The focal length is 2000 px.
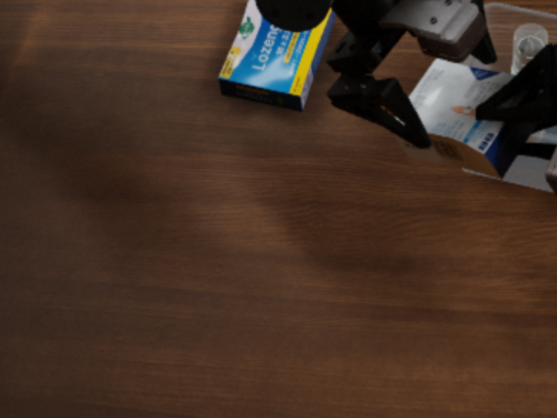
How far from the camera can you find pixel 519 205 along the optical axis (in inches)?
69.34

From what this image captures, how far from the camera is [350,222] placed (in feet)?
5.800

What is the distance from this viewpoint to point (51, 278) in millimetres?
1765

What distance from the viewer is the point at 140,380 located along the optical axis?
5.596 feet

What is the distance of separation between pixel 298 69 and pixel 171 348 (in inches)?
11.38

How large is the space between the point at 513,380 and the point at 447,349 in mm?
62

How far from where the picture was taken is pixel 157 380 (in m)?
1.704

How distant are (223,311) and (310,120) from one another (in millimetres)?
208

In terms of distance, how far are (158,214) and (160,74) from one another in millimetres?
152

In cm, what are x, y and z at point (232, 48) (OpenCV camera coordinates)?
(-4.2, -14.8, 184.2)

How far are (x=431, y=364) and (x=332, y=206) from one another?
179 mm

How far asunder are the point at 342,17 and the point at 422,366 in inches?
12.88

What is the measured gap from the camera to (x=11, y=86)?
187.6 cm

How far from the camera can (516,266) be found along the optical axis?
173.0cm

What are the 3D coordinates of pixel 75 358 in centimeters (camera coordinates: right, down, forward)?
(-17.3, 12.8, 172.2)

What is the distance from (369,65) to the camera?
59.75 inches

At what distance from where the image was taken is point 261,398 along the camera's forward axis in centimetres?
168.7

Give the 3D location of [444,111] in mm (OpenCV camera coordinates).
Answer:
(135, -79, 1623)
